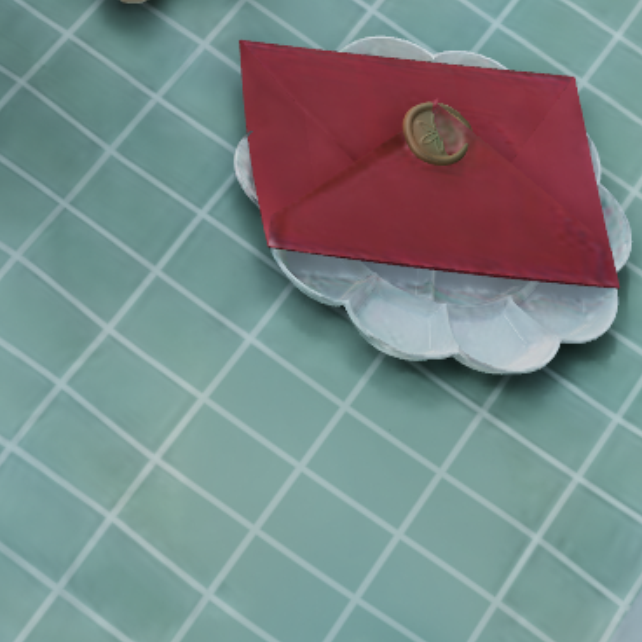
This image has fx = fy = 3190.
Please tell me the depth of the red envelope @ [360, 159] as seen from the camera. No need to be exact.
It's 138 centimetres away.
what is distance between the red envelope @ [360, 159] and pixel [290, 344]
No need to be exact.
roughly 9 centimetres
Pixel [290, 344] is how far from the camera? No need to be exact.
I'd say 134 centimetres.
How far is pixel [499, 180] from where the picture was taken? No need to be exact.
Maybe 139 centimetres.
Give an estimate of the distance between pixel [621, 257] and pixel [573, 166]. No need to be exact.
I get 5 centimetres.
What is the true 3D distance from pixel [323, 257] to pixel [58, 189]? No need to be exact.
Around 12 centimetres.
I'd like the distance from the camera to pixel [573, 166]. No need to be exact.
142 centimetres, roughly.
